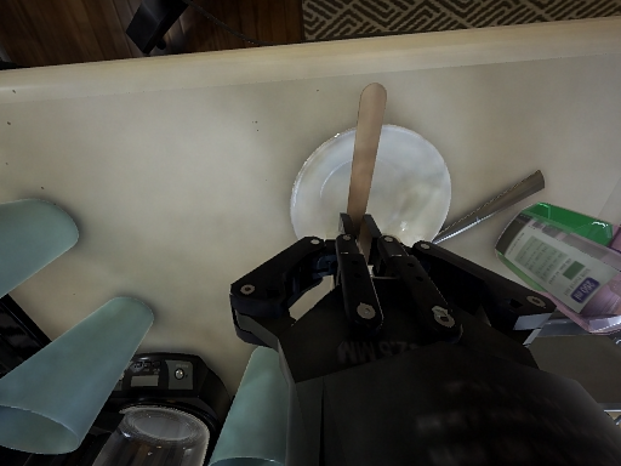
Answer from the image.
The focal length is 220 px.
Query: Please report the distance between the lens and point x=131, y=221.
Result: I'd say 23.8 cm.
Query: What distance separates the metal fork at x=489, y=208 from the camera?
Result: Estimated at 21.8 cm.
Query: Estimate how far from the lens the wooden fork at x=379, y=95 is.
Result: Close to 13.0 cm.
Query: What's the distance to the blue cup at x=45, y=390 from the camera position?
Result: Its depth is about 18.2 cm.
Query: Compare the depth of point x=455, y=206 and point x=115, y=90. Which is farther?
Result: Point x=455, y=206 lies farther out.
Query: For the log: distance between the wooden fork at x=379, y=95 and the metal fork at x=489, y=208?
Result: Around 17.0 cm.
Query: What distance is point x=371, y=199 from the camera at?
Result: About 22.0 cm from the camera.
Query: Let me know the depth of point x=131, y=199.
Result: It's roughly 22.6 cm from the lens.
